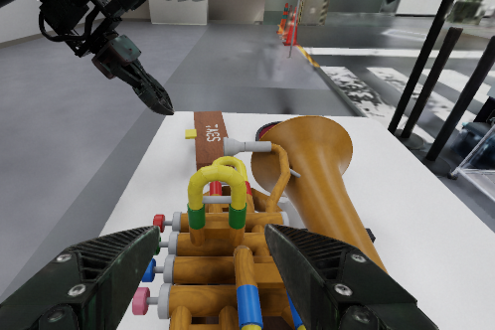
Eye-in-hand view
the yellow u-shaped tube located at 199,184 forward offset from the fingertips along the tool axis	22 millimetres
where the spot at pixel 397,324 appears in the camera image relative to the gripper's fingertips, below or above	below
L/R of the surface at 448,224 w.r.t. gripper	right
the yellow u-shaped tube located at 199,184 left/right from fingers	10 millimetres to the left
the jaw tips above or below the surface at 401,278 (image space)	above
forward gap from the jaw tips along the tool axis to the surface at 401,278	154 millimetres
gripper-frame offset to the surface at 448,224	375 millimetres to the right, 92 millimetres down, 230 millimetres forward
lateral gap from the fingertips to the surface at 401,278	244 millimetres to the right
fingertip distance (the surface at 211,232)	57 millimetres
